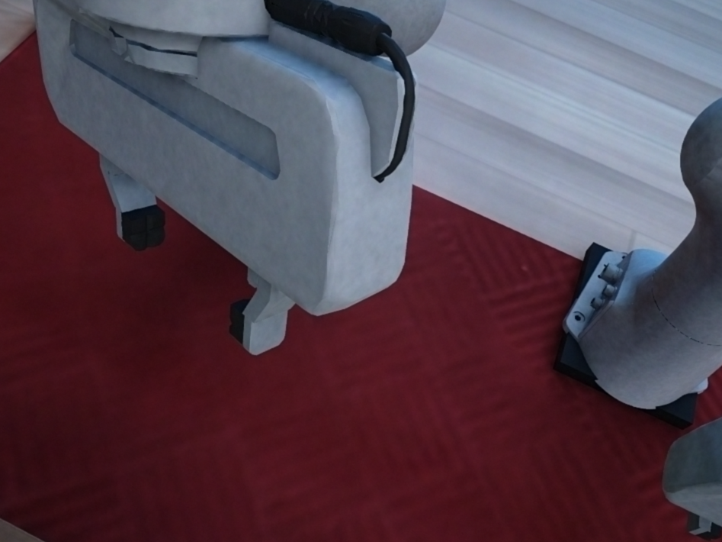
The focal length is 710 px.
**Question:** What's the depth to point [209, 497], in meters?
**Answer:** 0.726 m.

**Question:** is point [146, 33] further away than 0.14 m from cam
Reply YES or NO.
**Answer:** YES.

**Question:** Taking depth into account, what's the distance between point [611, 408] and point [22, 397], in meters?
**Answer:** 0.682 m.

